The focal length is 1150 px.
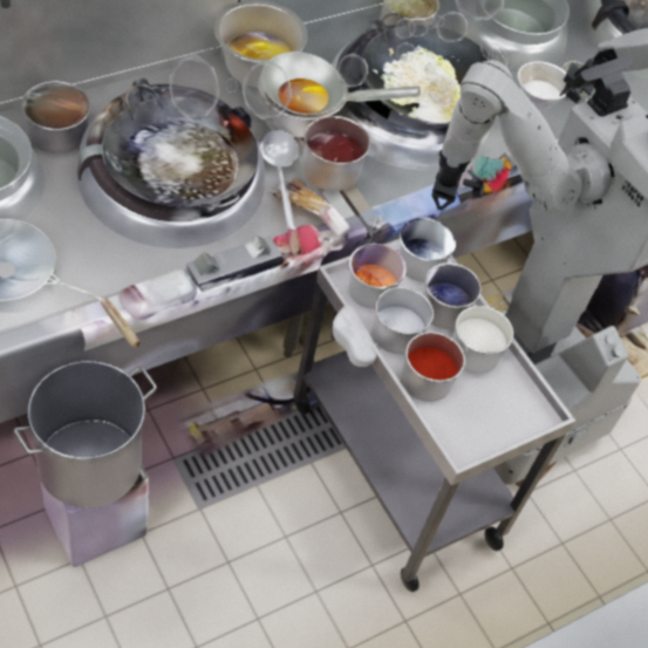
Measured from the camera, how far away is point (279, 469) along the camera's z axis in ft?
12.39

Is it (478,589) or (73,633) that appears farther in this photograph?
(478,589)

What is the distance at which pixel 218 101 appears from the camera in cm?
349.1

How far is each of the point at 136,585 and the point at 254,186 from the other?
1.25 m

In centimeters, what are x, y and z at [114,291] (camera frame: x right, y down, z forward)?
(-58.6, -9.2, 321.0)

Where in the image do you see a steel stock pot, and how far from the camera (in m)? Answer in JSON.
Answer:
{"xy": [80, 450], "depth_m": 3.311}

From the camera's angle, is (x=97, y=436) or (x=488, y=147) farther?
(x=488, y=147)

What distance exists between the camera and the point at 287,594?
3523mm

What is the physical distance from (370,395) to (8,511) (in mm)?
1187

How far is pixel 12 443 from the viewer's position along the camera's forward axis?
12.137 ft

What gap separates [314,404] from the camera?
394.3cm

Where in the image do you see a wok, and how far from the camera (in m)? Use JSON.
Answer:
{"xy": [229, 147], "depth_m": 3.430}

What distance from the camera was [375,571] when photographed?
11.839 ft

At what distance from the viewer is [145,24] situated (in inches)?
139.67

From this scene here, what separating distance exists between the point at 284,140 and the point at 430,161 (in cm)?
46.9

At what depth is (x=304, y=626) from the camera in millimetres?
3470

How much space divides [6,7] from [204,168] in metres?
0.71

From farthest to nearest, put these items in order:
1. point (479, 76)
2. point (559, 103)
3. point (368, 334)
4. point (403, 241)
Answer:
point (559, 103)
point (403, 241)
point (368, 334)
point (479, 76)

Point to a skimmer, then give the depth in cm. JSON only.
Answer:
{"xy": [2, 245], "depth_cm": 322.6}

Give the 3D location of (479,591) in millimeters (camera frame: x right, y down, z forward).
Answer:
(487, 835, 3617)
